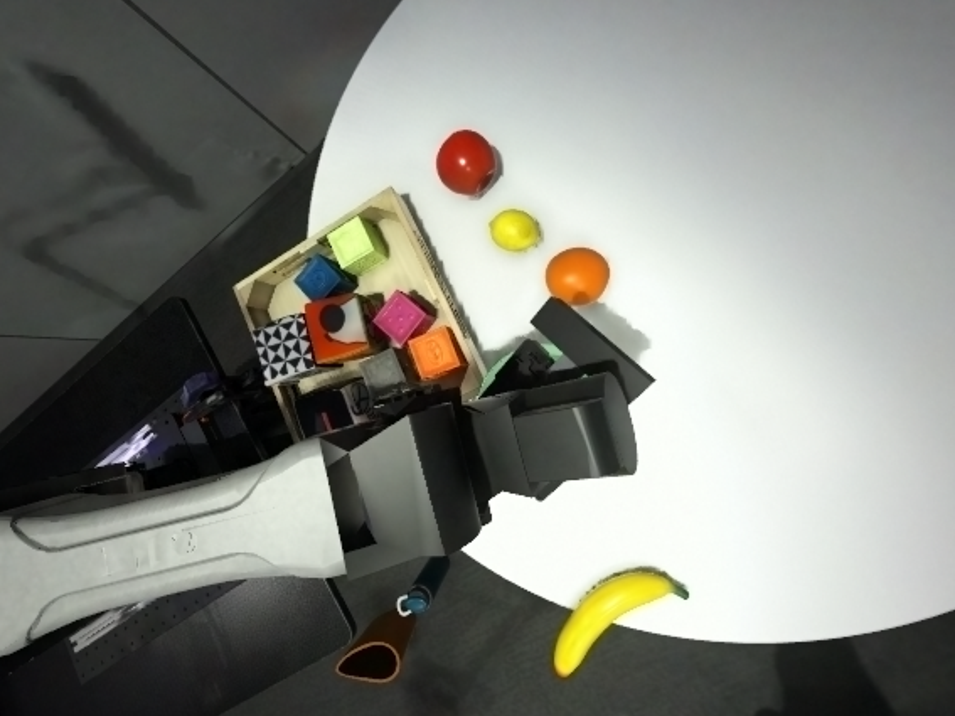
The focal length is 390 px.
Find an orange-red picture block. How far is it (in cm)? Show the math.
Position in the image: (342, 324)
Endpoints: (340, 296), (353, 360)
Size in the image = √((353 − 340)² + (360 − 296)²) = 65 px
True size ≈ 8.4 cm
Depth = focal length × true size / size in the image = 390 × 8.4 / 65 = 50.4 cm
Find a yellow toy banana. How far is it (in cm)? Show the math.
Position in the image: (640, 592)
Endpoints: (555, 648), (664, 578)
Size in the image = √((664 − 555)² + (648 − 578)²) = 130 px
True size ≈ 15.6 cm
Depth = focal length × true size / size in the image = 390 × 15.6 / 130 = 46.8 cm
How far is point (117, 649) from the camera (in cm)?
63.7
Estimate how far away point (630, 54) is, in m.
0.500
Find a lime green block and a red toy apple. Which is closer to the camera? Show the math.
Lime green block: at (357, 248), depth ≈ 53.1 cm
Red toy apple: at (462, 164), depth ≈ 48.1 cm
Depths: 48.1 < 53.1
Closer: red toy apple
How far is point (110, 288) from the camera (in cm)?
149.3
